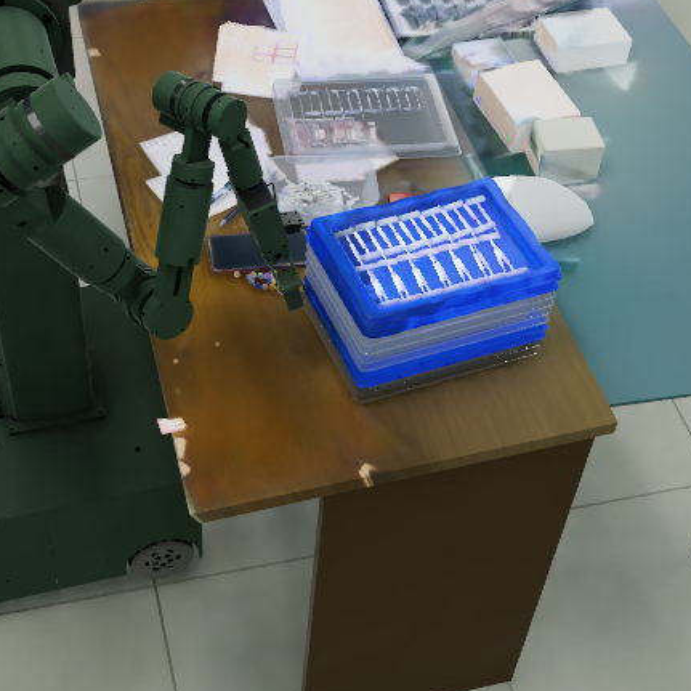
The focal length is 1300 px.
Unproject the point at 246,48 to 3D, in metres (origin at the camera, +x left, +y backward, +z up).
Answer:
(0.189, -2.494, 0.566)

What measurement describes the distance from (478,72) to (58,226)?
1.041 metres

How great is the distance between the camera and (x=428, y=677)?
94.29 inches

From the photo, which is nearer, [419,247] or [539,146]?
[419,247]

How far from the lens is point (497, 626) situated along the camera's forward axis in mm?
2318

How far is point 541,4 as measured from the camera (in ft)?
8.628

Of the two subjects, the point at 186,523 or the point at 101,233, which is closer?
the point at 101,233

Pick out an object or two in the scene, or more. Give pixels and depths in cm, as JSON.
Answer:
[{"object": "small white carton", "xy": [579, 143], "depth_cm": 226.3}]

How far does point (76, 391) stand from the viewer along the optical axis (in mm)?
2411

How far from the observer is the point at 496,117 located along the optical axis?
2372 mm

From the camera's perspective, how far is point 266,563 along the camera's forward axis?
2.647 m

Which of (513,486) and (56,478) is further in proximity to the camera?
(56,478)

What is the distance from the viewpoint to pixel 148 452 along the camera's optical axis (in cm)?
241.9

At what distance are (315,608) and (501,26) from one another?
1.232 metres

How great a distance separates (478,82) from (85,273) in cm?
99.9

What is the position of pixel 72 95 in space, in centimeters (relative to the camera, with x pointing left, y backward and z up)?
(32.3, -155.6, 29.7)

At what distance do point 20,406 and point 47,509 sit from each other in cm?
20.5

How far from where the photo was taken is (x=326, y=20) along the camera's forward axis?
8.467ft
